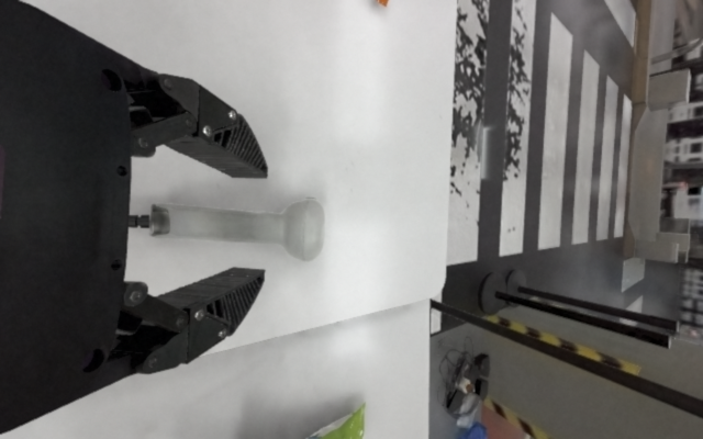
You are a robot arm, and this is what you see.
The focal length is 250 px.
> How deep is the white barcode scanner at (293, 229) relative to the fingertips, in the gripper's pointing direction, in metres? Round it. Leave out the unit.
0.04
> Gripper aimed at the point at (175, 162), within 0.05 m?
No.
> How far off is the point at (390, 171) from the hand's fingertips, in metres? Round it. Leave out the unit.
0.25
